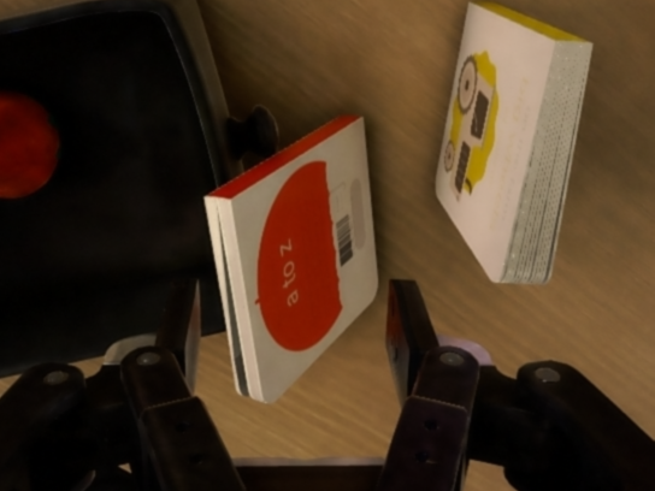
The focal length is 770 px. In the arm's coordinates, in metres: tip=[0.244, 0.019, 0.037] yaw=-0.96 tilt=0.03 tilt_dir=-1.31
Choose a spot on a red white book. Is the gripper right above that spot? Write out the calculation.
Red white book: at (264, 261)
Going straight down, the gripper lands at: (279, 197)
Error right in the picture ≈ -0.006 m
Error up in the picture ≈ -0.021 m
Picture right, in the arm's axes = (cos(yaw), sin(yaw)) = (cos(-0.96), sin(-0.96)) = (0.574, -0.819)
Picture up, in the arm's axes = (-sin(yaw), cos(yaw)) = (0.819, 0.574)
Move = error right × picture right + error up × picture up = -0.006 × (0.574, -0.819) + (-0.021) × (0.819, 0.574) = (-0.021, -0.007) m
Target = tip + move = (0.244, 0.019) + (-0.021, -0.007) = (0.223, 0.012) m
Length of the move = √((-0.021)² + (-0.007)²) = 0.022 m
Lined up (within 0.02 m)? 0.022 ≥ 0.02, so no
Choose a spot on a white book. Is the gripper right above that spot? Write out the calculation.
White book: at (485, 190)
Going straight down, the gripper lands at: (279, 197)
Error right in the picture ≈ 0.078 m
Error up in the picture ≈ 0.004 m
Picture right, in the arm's axes = (cos(yaw), sin(yaw)) = (cos(-0.96), sin(-0.96)) = (0.574, -0.819)
Picture up, in the arm's axes = (-sin(yaw), cos(yaw)) = (0.819, 0.574)
Move = error right × picture right + error up × picture up = 0.078 × (0.574, -0.819) + 0.004 × (0.819, 0.574) = (0.048, -0.062) m
Target = tip + move = (0.244, 0.019) + (0.048, -0.062) = (0.292, -0.043) m
Length of the move = √(0.048² + (-0.062)²) = 0.078 m
Lined up (within 0.02 m)? 0.078 ≥ 0.02, so no
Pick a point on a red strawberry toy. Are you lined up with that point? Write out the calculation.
Red strawberry toy: at (21, 135)
Going straight down, the gripper lands at: (279, 197)
Error right in the picture ≈ -0.103 m
Error up in the picture ≈ 0.018 m
Picture right, in the arm's axes = (cos(yaw), sin(yaw)) = (cos(-0.96), sin(-0.96)) = (0.574, -0.819)
Picture up, in the arm's axes = (-sin(yaw), cos(yaw)) = (0.819, 0.574)
Move = error right × picture right + error up × picture up = -0.103 × (0.574, -0.819) + 0.018 × (0.819, 0.574) = (-0.044, 0.095) m
Target = tip + move = (0.244, 0.019) + (-0.044, 0.095) = (0.200, 0.114) m
Length of the move = √((-0.044)² + 0.095²) = 0.105 m
Lined up (within 0.02 m)? 0.105 ≥ 0.02, so no
